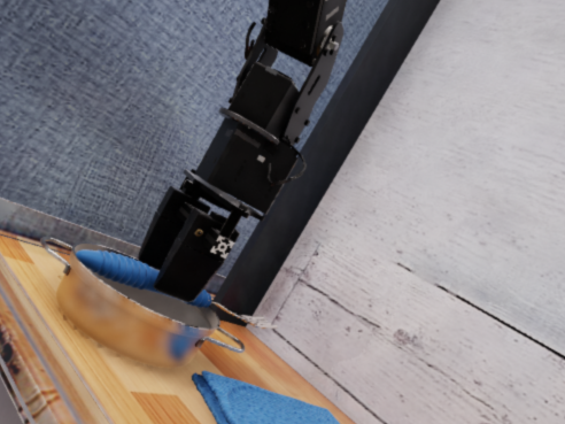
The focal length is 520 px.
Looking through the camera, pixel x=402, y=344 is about 39.2 centimeters away.
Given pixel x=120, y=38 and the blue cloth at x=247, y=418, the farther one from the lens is pixel x=120, y=38.
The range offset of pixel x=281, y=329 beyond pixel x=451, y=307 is 7.6 centimeters.
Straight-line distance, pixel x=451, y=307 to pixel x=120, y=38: 29.9 centimeters.
